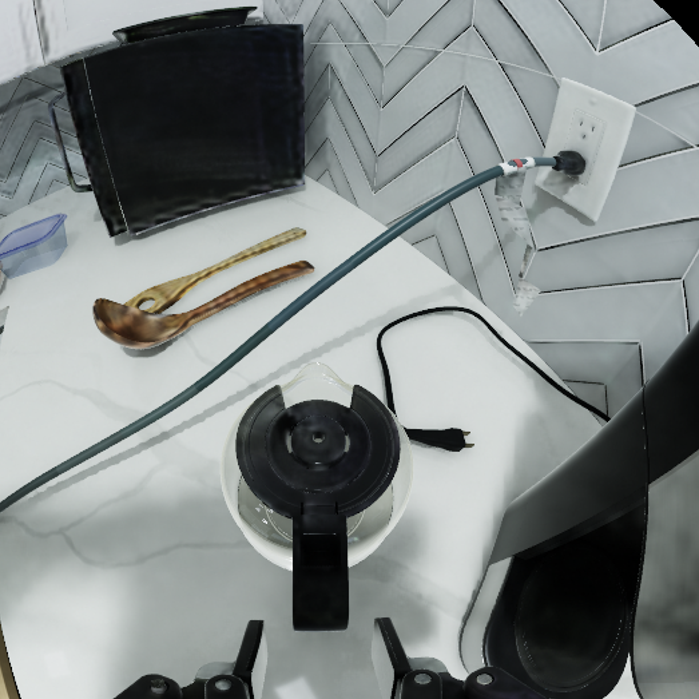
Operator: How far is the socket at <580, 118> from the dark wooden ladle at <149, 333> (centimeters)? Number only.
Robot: 49.7
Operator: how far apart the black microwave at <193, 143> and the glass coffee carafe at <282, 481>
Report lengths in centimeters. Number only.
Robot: 53.3
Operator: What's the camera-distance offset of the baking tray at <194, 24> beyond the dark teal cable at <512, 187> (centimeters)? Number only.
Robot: 8.4
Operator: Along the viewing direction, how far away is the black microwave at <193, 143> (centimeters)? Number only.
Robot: 46.4
